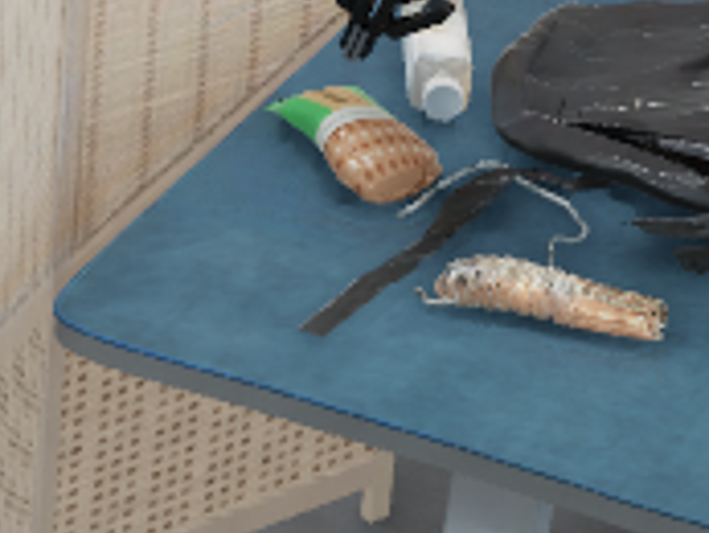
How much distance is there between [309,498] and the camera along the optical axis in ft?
14.20

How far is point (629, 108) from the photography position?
3630 mm

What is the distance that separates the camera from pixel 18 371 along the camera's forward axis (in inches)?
148.37

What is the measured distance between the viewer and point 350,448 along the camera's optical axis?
14.263ft

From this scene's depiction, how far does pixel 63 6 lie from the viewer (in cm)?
373.7

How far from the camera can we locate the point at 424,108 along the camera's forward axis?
361.4 centimetres

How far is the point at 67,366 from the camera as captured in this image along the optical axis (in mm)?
3987

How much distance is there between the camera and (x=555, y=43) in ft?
12.21

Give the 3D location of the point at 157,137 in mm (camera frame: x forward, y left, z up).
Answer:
(3928, 193, 127)

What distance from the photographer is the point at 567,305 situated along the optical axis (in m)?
3.32
